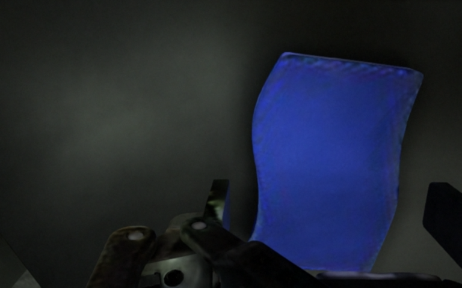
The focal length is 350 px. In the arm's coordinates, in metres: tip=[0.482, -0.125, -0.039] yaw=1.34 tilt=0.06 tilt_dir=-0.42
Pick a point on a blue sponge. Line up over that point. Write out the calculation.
Blue sponge: at (331, 132)
Where the gripper would land: (317, 180)
Offset right in the image: about 0.004 m
Offset up in the image: about 0.025 m
Image right, in the arm's axes = (cos(yaw), sin(yaw)) = (cos(1.34), sin(1.34)) = (0.229, 0.973)
Image up, in the arm's axes = (-sin(yaw), cos(yaw)) = (-0.973, 0.229)
Move = offset right * image right + offset up * image up = 0.004 * (0.229, 0.973) + 0.025 * (-0.973, 0.229) = (-0.023, 0.010) m
Goal = tip + move = (0.482, -0.125) + (-0.023, 0.010) = (0.459, -0.115) m
Length of the move = sqrt((-0.023)^2 + 0.010^2) = 0.025 m
Lined up before the move (within 0.02 m)? 0.025 >= 0.02, so no
